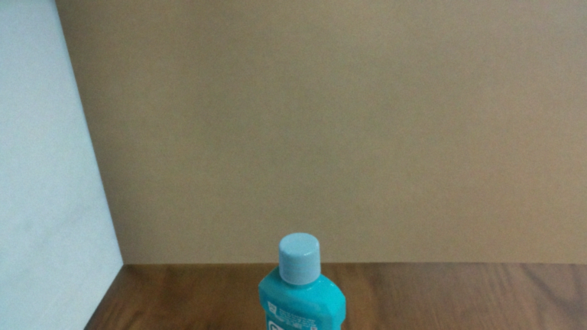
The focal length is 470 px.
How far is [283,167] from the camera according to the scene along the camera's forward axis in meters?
0.578

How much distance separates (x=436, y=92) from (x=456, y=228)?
0.185 metres

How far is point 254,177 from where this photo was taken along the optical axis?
1.923 ft

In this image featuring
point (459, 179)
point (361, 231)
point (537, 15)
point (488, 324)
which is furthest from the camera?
point (361, 231)

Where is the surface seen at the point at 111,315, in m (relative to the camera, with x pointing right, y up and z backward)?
(-0.216, -0.180, -0.563)

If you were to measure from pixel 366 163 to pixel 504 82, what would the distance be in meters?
0.177

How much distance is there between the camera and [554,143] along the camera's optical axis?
54.6cm

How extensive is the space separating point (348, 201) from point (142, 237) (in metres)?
0.279

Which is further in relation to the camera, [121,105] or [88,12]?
[121,105]

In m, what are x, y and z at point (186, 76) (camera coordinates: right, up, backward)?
(-0.121, 0.100, -0.533)

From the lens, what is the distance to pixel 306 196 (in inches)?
23.42

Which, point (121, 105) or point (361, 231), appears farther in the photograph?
point (361, 231)

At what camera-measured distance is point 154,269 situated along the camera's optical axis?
2.103 ft

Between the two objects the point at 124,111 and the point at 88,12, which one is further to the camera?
the point at 124,111

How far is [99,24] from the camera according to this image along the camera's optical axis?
0.511 metres

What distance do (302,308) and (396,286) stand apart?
0.793ft

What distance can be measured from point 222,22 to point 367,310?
36.5 cm

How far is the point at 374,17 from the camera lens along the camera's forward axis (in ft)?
1.628

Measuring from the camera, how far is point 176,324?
1.792 ft

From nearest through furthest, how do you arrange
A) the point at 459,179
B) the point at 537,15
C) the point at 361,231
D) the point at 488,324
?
the point at 537,15, the point at 488,324, the point at 459,179, the point at 361,231

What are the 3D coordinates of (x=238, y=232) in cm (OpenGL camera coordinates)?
(-7.3, -8.9, -62.3)

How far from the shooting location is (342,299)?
0.391 m

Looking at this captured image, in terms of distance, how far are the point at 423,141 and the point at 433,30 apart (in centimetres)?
12.8
